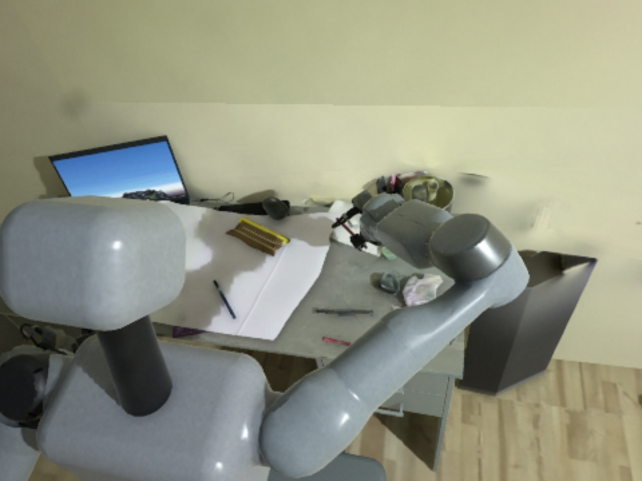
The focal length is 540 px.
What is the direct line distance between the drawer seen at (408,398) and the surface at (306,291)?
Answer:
0.41 metres
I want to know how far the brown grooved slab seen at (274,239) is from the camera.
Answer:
1.54 metres
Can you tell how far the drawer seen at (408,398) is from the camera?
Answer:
1.47 metres
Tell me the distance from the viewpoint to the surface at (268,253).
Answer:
1.51 metres
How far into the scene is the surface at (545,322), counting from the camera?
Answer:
1.73 metres
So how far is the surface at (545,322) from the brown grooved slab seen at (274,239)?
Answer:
0.90 metres
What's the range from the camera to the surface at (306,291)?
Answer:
1.41 metres
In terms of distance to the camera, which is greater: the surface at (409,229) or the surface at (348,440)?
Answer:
The surface at (409,229)
